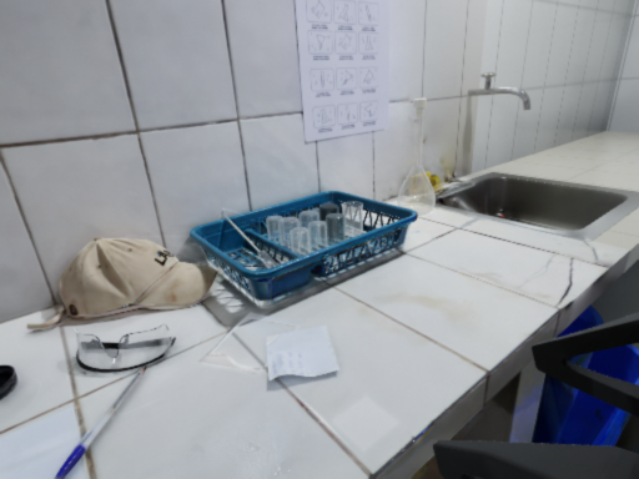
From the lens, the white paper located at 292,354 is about five hundred two millimetres away.
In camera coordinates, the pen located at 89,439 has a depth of three hundred eighty-eight millimetres.
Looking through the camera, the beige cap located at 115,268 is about six hundred seven millimetres away.
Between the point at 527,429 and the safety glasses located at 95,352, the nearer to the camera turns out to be the safety glasses located at 95,352.
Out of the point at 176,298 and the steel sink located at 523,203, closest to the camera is the point at 176,298.
